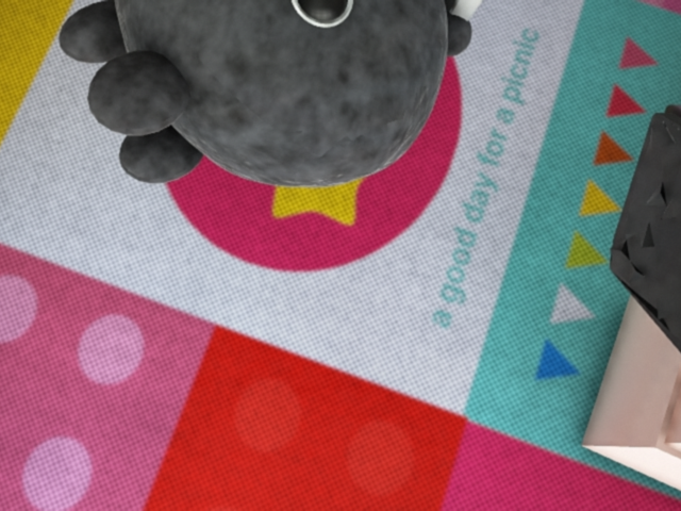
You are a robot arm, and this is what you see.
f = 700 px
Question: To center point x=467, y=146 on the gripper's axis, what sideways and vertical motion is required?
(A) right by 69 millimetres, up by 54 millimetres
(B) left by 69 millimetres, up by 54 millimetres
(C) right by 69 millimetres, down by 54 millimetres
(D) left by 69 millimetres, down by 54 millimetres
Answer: C

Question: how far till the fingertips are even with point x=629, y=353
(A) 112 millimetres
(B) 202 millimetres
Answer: A

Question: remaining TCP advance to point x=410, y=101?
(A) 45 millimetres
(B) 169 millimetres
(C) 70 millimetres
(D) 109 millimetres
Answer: A

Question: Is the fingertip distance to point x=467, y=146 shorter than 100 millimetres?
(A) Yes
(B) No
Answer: B

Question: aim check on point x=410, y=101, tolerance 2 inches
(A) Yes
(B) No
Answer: A

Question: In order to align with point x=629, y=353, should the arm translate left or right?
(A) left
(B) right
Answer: B

